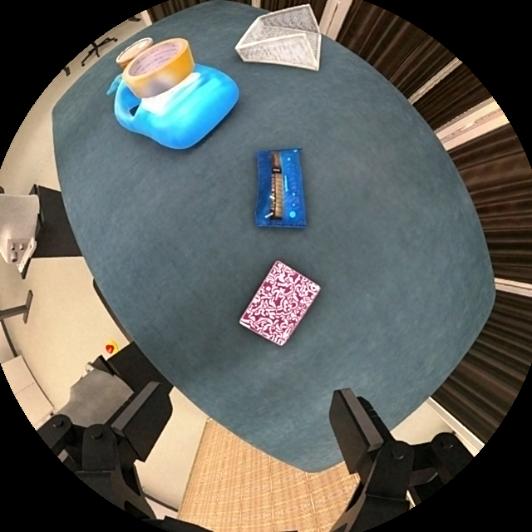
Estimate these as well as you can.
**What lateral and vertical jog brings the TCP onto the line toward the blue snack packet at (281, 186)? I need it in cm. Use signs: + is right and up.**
(2.7, 15.4)

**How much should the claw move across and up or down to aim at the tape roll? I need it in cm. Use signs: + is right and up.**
(-10.1, 30.2)

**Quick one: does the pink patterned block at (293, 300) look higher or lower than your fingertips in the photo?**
higher

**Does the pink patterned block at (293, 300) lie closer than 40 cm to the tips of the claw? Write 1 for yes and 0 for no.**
1

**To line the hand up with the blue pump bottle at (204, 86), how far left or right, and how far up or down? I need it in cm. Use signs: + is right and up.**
(-6.8, 28.3)

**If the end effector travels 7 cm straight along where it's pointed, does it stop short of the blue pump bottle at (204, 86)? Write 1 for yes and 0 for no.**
1

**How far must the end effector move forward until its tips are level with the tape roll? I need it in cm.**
7.4

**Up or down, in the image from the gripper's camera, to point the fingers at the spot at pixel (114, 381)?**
down

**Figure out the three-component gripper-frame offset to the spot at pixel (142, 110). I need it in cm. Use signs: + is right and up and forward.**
(-15.1, 26.1, 9.5)

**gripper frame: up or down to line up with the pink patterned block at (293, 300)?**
up

